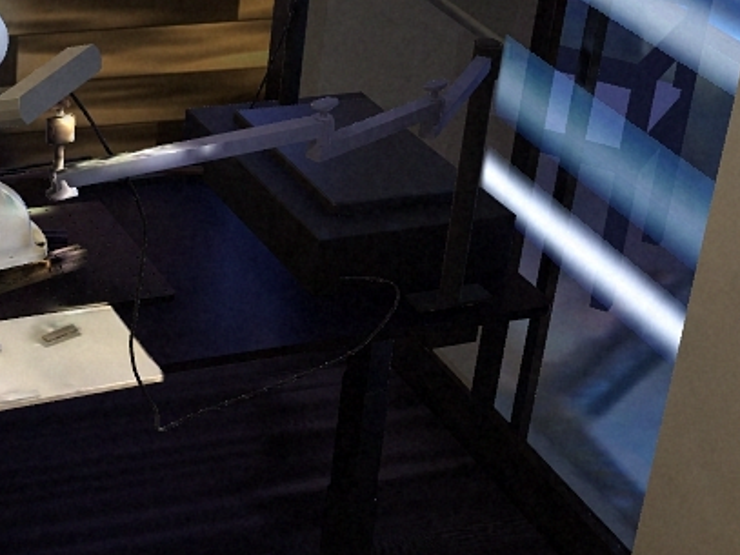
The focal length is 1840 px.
Looking at the spot at (444, 270) and the spot at (386, 530), what sits nearer the lens is the spot at (444, 270).
The range from the camera to the spot at (419, 250) is 2.6 metres.
When the white board at (59, 341) and the spot at (222, 523) are compared by distance to the camera, the closer is the white board at (59, 341).
The spot at (666, 541) lies at roughly 2.4 metres from the camera.
Measured in 3D, the distance from the white board at (59, 341) to the spot at (386, 530) is 1.4 metres.
Of the spot at (340, 543) and the spot at (55, 350), the one sitting further away is the spot at (340, 543).
